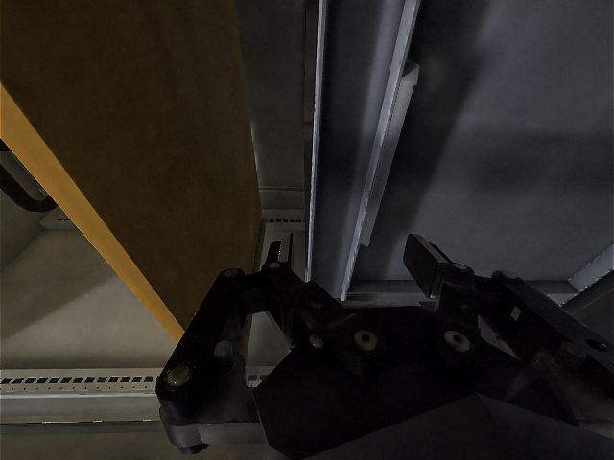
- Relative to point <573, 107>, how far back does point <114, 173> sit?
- 3.4 cm
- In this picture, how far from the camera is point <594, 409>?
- 6.7 cm
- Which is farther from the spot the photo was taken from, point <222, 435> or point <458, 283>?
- point <458, 283>
